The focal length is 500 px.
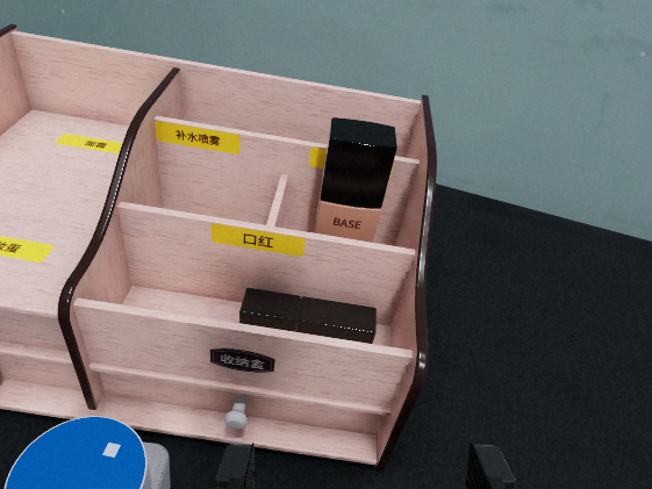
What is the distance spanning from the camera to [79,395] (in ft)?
0.932

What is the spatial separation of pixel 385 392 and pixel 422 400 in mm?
81

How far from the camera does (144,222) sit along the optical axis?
0.879ft

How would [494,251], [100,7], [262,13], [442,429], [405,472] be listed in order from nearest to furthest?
[405,472], [442,429], [494,251], [262,13], [100,7]

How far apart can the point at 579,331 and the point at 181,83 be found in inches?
13.61

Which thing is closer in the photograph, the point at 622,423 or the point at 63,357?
the point at 63,357

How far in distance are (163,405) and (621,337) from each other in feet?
1.117

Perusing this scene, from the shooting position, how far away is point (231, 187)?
1.055 feet

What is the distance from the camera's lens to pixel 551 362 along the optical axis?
0.360 meters

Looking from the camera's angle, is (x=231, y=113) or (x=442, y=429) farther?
(x=231, y=113)

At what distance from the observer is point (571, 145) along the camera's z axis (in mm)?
477

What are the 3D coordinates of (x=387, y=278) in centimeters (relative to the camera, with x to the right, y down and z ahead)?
(3.4, 1.9, 27.8)

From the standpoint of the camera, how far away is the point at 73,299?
230mm

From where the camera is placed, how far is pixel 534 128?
47.7 centimetres

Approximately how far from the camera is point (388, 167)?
0.270m

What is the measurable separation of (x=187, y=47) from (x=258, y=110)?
0.232m

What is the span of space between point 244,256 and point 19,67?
212mm

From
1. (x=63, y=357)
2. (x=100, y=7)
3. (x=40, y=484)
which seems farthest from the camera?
(x=100, y=7)

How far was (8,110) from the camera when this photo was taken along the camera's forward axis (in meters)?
0.334

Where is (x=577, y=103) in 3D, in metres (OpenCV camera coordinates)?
(0.227, -0.127, 0.453)

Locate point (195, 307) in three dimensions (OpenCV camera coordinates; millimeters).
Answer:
(-77, 37, 296)

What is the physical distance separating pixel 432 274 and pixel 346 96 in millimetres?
166

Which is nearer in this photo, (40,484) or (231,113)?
(40,484)
